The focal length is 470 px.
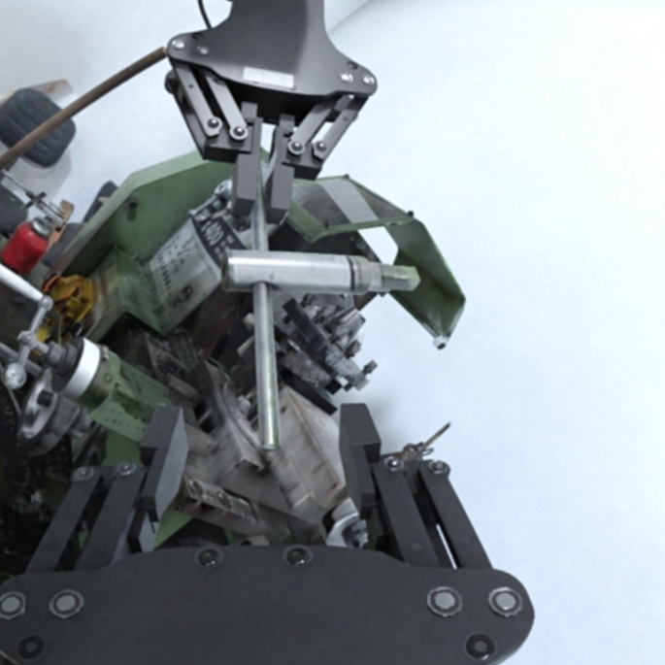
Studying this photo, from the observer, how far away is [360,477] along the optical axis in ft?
0.330

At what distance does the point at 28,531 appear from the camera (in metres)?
0.325

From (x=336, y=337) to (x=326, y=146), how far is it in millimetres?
176

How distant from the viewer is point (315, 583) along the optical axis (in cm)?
6.7

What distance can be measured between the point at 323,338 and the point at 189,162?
40.6 cm

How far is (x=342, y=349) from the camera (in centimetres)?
36.9

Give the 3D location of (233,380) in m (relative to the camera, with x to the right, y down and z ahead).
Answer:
(-0.078, 0.037, 0.363)

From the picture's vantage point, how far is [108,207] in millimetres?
598

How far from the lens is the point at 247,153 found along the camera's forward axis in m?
0.171

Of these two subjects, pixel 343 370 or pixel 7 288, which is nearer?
pixel 343 370

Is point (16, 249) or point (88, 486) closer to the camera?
point (88, 486)

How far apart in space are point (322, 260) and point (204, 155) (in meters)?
0.064

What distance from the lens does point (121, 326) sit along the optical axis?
471 millimetres

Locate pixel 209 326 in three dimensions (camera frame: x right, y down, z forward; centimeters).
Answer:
(-13.6, -0.7, 51.1)

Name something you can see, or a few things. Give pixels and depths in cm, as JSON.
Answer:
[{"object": "long brown rod", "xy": [67, 111], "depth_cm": 51.2}, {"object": "green chuck guard", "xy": [442, 294], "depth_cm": 50.2}]

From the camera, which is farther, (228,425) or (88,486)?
(228,425)

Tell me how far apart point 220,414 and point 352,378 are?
10.7 cm

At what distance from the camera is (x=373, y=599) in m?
0.065
